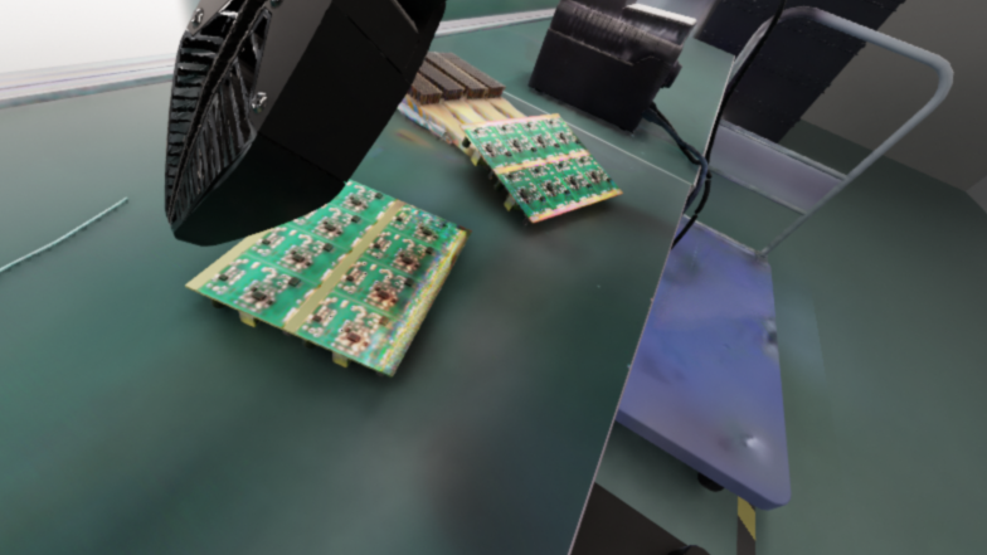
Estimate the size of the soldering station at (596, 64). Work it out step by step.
Physical span ~ 14.4 cm
Edges: (542, 44), (659, 88)
Apparent span = sqrt((659 - 542)**2 + (88 - 44)**2) = 125 px
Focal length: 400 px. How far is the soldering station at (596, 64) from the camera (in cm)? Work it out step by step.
Depth = focal length * physical span / apparent span = 400 * 14.4 / 125 = 46.1 cm
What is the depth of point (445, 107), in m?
0.368
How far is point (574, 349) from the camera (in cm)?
22.4
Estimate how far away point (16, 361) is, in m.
0.147
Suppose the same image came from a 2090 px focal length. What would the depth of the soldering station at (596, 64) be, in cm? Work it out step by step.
Depth = focal length * physical span / apparent span = 2090 * 14.4 / 125 = 240.8 cm
